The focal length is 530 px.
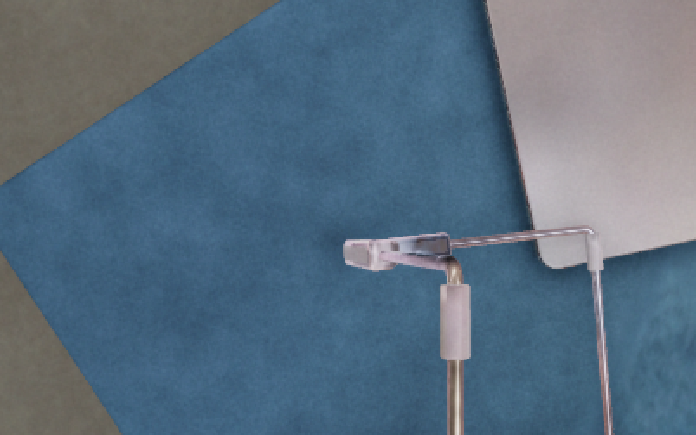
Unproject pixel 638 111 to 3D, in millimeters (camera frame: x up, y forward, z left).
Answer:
(66, 310, -180)

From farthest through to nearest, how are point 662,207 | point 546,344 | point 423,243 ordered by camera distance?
point 546,344, point 662,207, point 423,243

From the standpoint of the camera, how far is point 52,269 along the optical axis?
378mm

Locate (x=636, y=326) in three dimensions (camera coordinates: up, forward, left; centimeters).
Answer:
(-7.1, 32.1, -18.9)

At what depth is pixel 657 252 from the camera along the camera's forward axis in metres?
0.321

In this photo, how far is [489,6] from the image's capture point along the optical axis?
327 millimetres

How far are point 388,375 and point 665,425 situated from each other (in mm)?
186

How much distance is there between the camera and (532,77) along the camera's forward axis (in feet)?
1.053

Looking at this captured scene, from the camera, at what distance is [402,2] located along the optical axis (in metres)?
0.353

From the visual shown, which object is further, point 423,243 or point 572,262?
point 572,262

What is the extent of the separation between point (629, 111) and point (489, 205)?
0.104 metres

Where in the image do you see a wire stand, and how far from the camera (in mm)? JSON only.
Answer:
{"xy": [454, 292], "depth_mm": 140}

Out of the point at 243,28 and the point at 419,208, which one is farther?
the point at 243,28

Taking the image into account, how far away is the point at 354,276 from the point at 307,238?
4.0 cm

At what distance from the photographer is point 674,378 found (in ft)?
1.035

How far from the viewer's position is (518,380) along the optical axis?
33.0 cm

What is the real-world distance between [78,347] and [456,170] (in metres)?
0.275

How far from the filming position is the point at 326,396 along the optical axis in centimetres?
34.8
